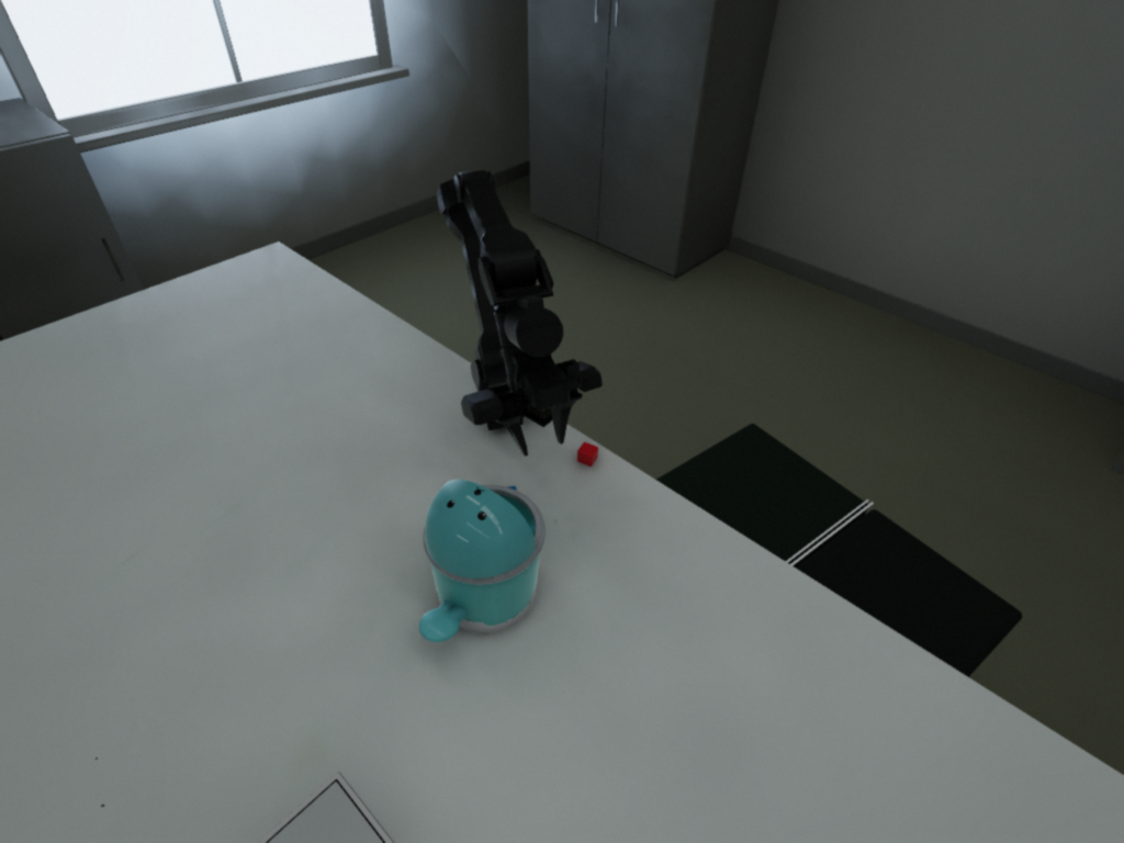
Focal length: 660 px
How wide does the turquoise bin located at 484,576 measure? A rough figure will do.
13 cm
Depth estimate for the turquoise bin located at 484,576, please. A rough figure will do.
74 cm
